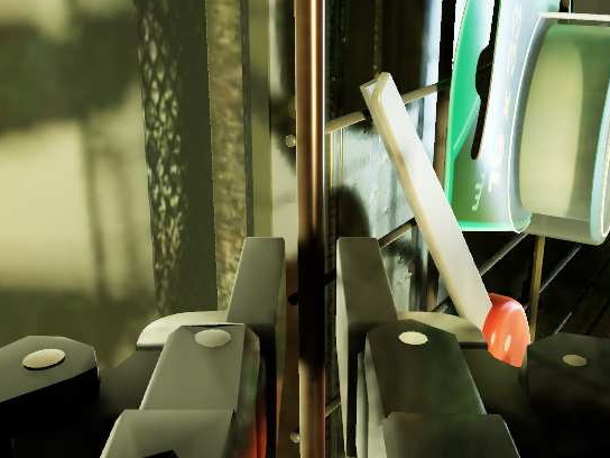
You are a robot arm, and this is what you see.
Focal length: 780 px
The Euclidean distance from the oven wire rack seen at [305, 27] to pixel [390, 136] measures three centimetres.
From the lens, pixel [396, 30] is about thirty centimetres away.
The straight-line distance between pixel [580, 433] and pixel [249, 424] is four centimetres.
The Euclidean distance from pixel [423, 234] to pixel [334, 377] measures sixteen centimetres.
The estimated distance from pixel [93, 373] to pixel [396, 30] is twenty-four centimetres.
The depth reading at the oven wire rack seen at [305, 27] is eleven centimetres.
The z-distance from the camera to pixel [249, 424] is eight centimetres.
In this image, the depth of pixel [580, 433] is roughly nine centimetres.
